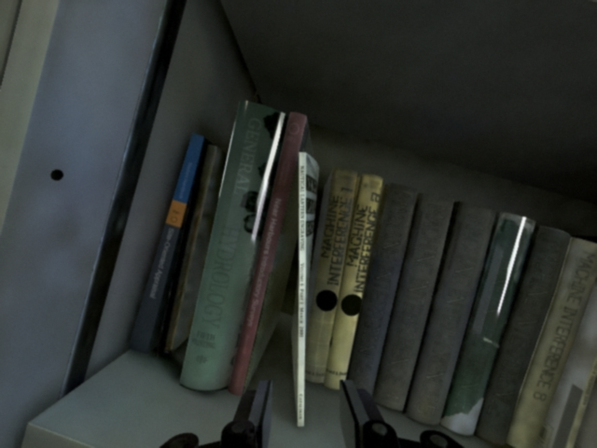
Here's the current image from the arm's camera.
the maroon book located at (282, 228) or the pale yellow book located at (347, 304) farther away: The pale yellow book
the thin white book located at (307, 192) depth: 8 inches
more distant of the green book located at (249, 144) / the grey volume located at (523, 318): The grey volume
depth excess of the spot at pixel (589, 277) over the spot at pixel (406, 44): 2 inches
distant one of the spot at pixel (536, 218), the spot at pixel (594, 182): The spot at pixel (536, 218)
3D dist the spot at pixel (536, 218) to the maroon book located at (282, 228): 19 inches
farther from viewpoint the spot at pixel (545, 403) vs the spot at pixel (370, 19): The spot at pixel (545, 403)
